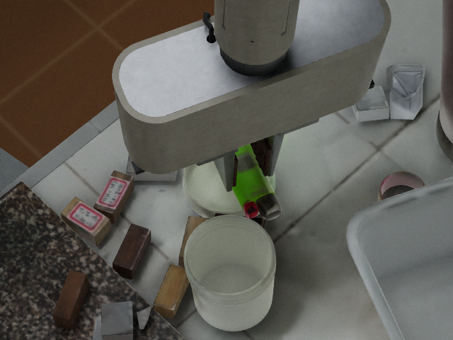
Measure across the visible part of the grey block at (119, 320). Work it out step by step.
Physical size: about 2.0 cm
Edge pixels: (101, 320), (133, 320)
Apparent size = 133 - 101 = 32 px
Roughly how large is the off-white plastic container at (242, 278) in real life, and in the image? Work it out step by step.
Physical size: about 7.5 cm
Edge pixels: (229, 214), (229, 330)
Apparent size = 330 - 214 = 116 px
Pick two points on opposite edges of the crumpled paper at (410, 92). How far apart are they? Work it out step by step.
Physical size: about 2.2 cm
Edge pixels: (390, 92), (422, 92)
Apparent size = 422 - 390 = 32 px
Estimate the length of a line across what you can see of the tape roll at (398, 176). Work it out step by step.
Physical size: about 2.7 cm
Edge pixels: (379, 189), (418, 176)
Apparent size = sqrt((418 - 379)^2 + (189 - 176)^2) = 41 px
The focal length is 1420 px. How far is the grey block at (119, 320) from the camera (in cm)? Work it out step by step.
Depth = focal length * physical size / apparent size = 1420 * 2.0 / 32 = 88.8 cm
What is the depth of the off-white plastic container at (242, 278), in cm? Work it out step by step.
Depth = focal length * physical size / apparent size = 1420 * 7.5 / 116 = 91.8 cm
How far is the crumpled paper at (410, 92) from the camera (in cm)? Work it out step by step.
Depth = focal length * physical size / apparent size = 1420 * 2.2 / 32 = 97.6 cm
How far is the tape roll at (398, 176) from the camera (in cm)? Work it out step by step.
Depth = focal length * physical size / apparent size = 1420 * 2.7 / 41 = 93.5 cm
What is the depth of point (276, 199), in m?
0.914
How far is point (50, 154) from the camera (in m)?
0.968
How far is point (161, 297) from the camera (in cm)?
89.3
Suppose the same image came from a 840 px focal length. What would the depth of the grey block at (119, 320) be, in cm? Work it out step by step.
Depth = focal length * physical size / apparent size = 840 * 2.0 / 32 = 52.5 cm
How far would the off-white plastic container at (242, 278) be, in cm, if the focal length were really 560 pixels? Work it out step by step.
Depth = focal length * physical size / apparent size = 560 * 7.5 / 116 = 36.2 cm
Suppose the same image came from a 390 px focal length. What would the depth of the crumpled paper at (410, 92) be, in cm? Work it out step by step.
Depth = focal length * physical size / apparent size = 390 * 2.2 / 32 = 26.8 cm
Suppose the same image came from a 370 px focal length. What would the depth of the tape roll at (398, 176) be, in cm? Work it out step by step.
Depth = focal length * physical size / apparent size = 370 * 2.7 / 41 = 24.4 cm
